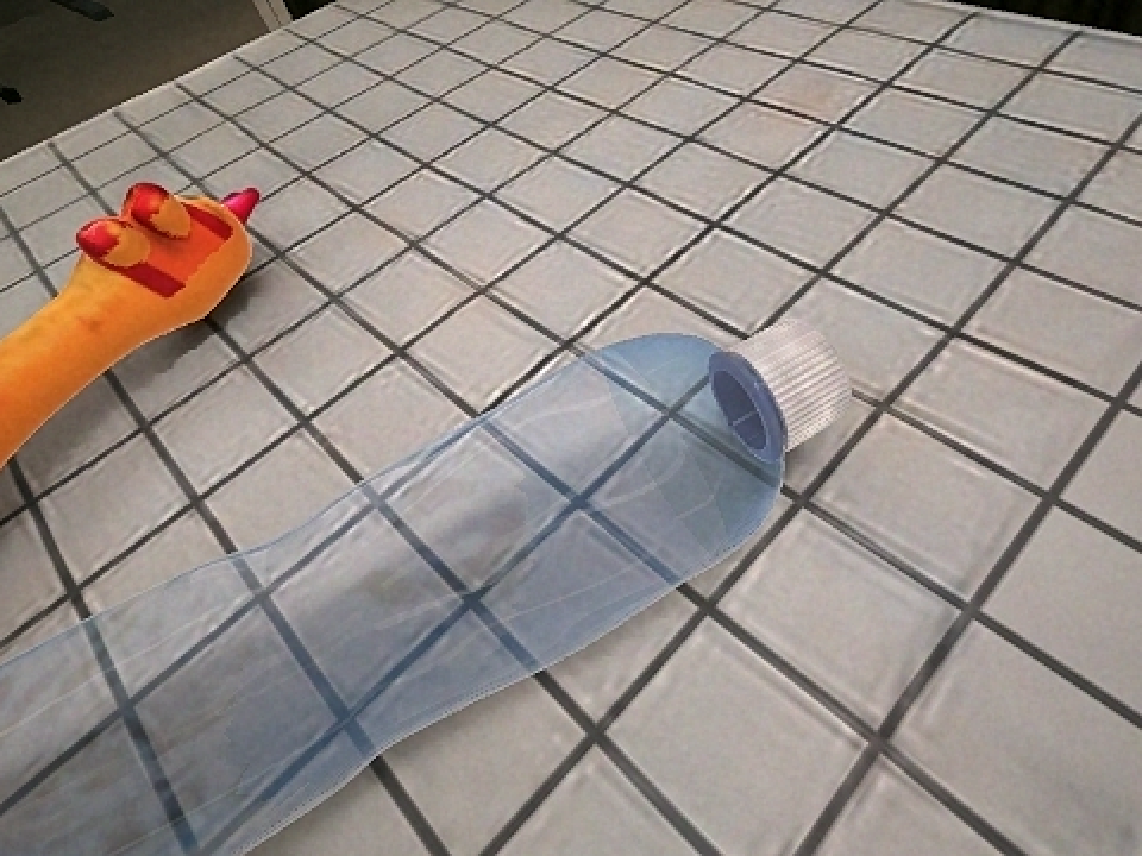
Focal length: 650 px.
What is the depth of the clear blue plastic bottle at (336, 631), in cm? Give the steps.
Real size ≈ 4.5 cm
Opposite edges: (284, 533), (394, 742)
Apparent size = √((394 - 284)² + (742 - 533)²) = 236 px
Depth = focal length · real size / apparent size = 650 · 4.5 / 236 = 12.4 cm
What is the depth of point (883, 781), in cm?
13.2
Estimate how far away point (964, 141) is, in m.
0.25
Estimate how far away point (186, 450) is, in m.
0.21
